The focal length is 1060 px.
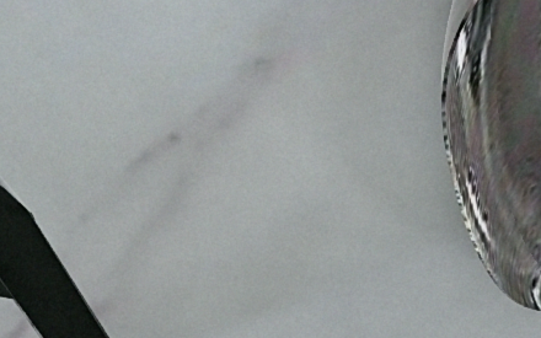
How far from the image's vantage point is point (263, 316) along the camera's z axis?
350mm

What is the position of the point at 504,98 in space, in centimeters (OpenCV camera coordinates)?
(5.8, -1.7, 26.2)

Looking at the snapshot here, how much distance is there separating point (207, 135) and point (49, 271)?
0.908ft

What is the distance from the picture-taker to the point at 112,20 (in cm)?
27.0

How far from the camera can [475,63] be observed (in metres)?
0.245

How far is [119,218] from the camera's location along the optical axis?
323 mm

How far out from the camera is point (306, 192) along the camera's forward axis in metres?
0.308

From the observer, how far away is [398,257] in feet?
1.063

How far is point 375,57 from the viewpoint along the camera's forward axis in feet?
0.887

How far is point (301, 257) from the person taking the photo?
0.328m

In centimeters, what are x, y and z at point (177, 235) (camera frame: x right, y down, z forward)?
(-2.8, 2.0, 32.6)

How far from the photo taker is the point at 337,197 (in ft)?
1.010

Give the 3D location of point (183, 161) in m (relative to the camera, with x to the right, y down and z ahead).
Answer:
(-0.025, -0.002, 0.303)
